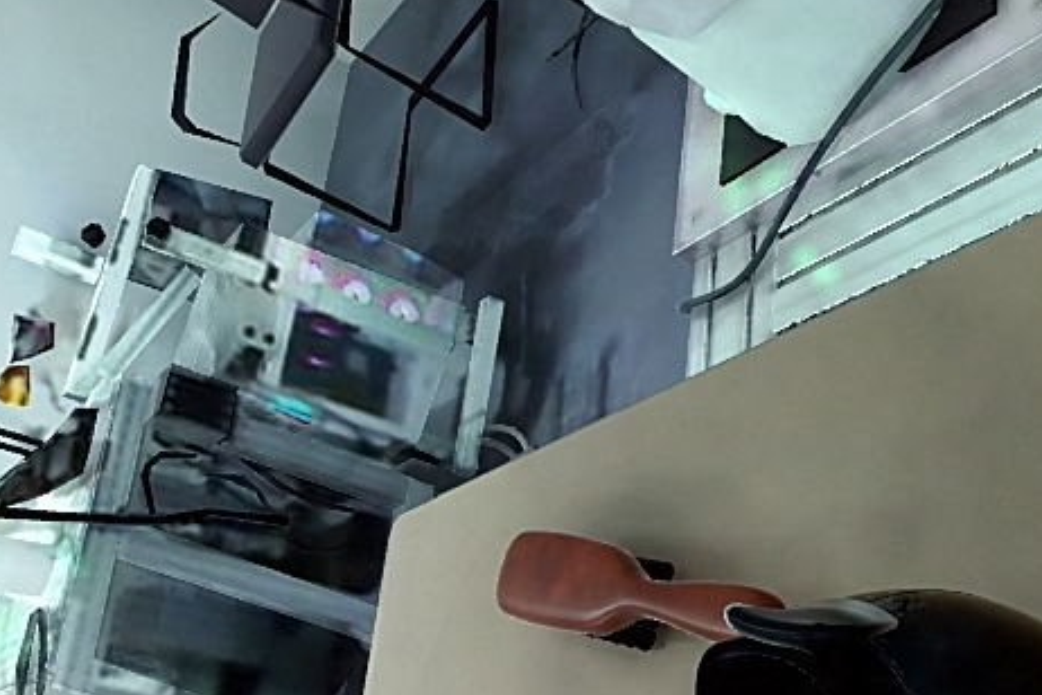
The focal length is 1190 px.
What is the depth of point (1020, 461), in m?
0.303
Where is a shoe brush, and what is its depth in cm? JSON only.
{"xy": [628, 590], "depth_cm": 38.1}
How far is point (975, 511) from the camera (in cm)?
31.1
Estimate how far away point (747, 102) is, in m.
0.599
